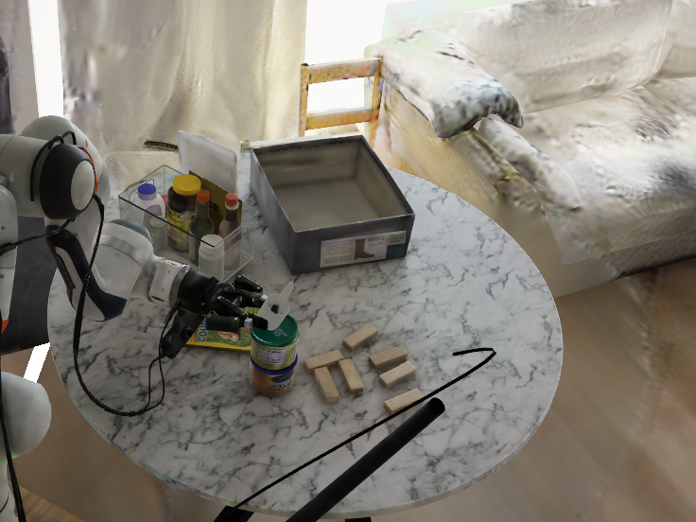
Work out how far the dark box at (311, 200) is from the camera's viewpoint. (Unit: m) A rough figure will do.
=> 2.4 metres.
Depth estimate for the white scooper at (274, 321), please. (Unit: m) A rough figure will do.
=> 1.8 metres.
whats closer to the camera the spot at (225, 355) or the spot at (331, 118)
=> The spot at (225, 355).
